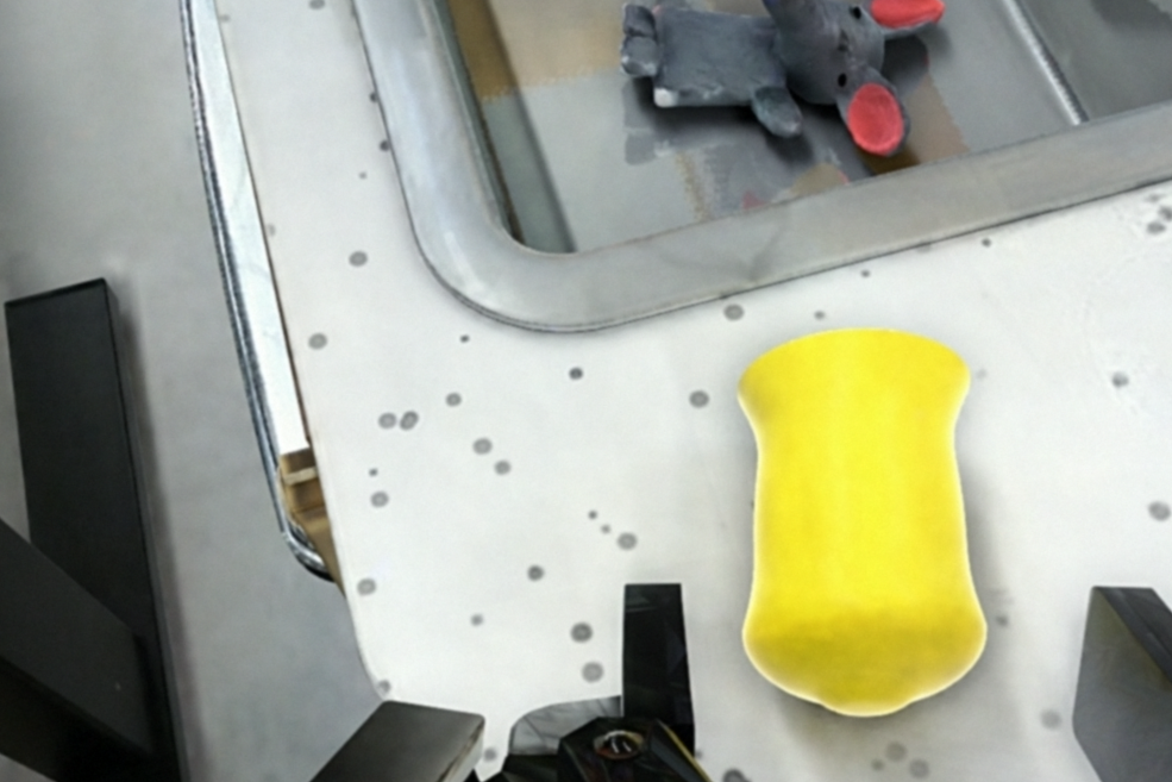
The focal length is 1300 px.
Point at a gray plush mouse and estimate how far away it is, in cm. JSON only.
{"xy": [719, 67], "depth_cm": 31.5}
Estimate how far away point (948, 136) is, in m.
0.319
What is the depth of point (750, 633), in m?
0.175
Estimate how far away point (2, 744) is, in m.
0.649
